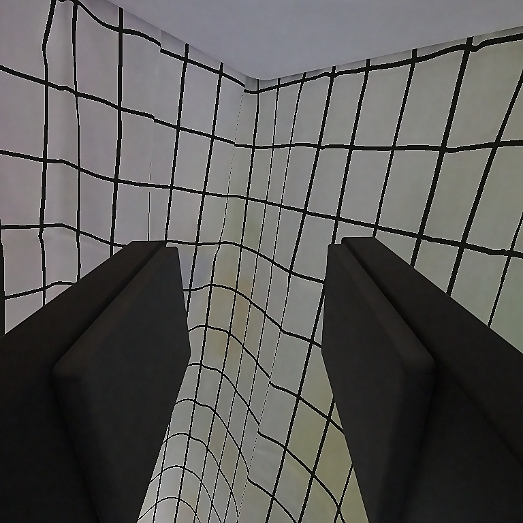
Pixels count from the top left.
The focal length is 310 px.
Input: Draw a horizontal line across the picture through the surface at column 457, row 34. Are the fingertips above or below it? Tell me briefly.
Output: In the picture, the fingertips are below the surface at column 457, row 34.
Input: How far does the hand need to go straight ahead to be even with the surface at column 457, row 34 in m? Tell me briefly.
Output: Around 0.271 meters to go.
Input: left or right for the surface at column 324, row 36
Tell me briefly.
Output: The surface at column 324, row 36? right.
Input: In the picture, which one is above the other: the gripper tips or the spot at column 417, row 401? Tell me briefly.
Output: The gripper tips appear above the spot at column 417, row 401 in the picture.
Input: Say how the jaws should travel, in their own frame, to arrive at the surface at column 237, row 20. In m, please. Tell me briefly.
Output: Move 0.024 meters left, 0.149 meters up and 0.344 meters forward.
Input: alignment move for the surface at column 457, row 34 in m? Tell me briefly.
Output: 0.175 meters right and 0.118 meters up.
